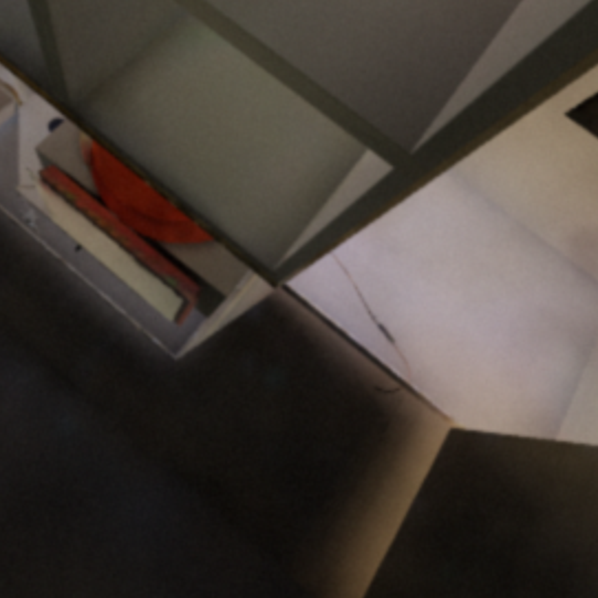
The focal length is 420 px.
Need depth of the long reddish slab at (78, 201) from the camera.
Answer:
Estimated at 779 mm.
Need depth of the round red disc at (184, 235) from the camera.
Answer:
Estimated at 873 mm.
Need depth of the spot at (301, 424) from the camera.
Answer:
Estimated at 1964 mm.
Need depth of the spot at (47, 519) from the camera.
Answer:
Estimated at 1508 mm.
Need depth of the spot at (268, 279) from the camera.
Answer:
Estimated at 523 mm.
